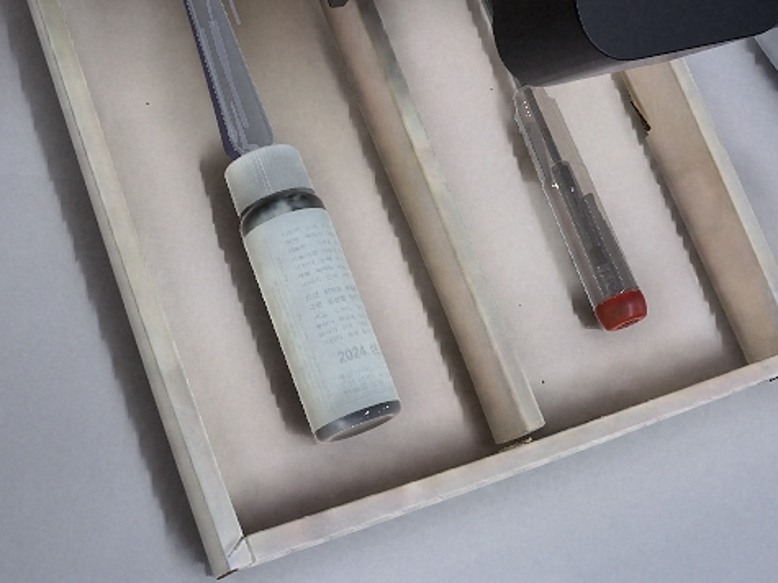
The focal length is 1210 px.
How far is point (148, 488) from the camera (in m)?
0.306
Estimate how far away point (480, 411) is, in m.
0.337
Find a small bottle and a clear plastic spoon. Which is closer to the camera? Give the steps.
Small bottle: at (307, 246), depth: about 31.0 cm
Clear plastic spoon: at (230, 94), depth: about 34.2 cm
Compare the depths: 31.0 < 34.2
Answer: small bottle
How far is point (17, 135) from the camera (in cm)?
32.7
